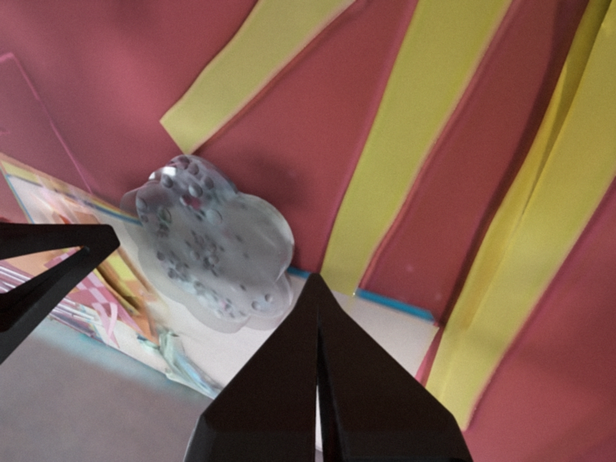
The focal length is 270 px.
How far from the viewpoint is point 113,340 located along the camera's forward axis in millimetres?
228

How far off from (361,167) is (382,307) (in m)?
0.065

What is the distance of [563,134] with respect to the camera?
0.068 meters

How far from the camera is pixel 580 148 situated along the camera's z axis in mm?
68

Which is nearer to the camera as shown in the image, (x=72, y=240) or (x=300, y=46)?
(x=300, y=46)

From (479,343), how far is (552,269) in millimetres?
44

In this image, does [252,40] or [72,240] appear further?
[72,240]

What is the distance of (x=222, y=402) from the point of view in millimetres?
47

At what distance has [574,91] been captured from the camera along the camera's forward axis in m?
0.064

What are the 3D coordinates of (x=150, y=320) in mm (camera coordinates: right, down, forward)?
(-133, 76, 226)

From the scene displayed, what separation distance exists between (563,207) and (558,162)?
0.014m

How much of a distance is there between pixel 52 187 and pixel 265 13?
192 millimetres

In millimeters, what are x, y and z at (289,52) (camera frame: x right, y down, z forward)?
(-6, -56, 83)

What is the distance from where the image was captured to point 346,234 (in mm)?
110

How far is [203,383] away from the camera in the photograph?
24.1 cm

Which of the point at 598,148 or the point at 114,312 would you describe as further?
the point at 114,312

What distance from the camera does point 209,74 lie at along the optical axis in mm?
97
